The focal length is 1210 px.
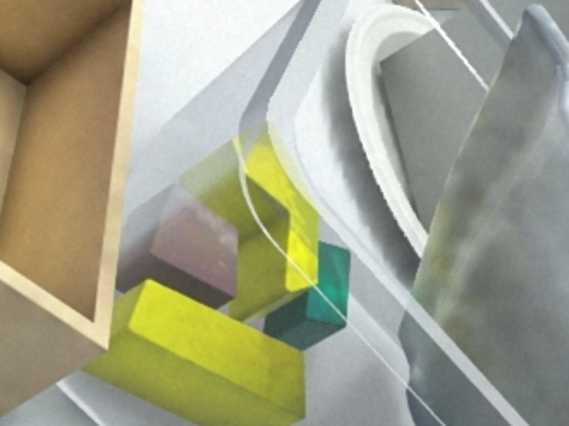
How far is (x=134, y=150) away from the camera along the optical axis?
1.479ft

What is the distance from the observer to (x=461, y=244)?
37.5 cm

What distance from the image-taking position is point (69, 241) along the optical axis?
0.334 m

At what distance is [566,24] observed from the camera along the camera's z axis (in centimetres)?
55.4

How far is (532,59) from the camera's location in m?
0.286

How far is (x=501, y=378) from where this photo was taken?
1.207ft
